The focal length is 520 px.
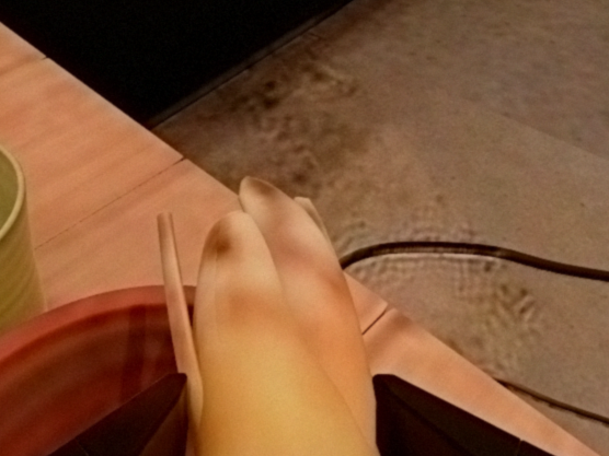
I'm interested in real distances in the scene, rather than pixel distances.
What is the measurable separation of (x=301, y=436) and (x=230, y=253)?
47mm

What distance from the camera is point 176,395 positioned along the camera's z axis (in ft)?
0.284

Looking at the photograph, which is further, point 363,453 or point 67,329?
point 67,329

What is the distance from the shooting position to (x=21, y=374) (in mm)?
151

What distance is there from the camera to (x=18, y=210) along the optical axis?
0.541ft

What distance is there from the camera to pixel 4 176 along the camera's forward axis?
19.1 cm

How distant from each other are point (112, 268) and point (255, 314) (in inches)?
6.64

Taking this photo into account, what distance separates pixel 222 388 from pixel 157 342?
3.49 inches

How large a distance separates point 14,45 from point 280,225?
0.349 meters

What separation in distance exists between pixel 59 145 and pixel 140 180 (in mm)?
60

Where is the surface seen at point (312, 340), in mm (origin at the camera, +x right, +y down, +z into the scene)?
(1, 22, 100)

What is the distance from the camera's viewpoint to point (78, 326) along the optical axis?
0.161m

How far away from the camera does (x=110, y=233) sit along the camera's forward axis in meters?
0.263

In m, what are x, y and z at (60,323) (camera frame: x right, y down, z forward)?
(-0.079, 0.031, 0.159)

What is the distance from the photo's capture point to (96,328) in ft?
0.536

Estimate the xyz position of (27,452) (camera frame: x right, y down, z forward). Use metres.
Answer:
(-0.092, 0.075, 0.156)

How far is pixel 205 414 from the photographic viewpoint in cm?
9.2

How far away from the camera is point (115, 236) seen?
26.2 centimetres

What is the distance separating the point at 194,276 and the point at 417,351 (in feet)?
0.362
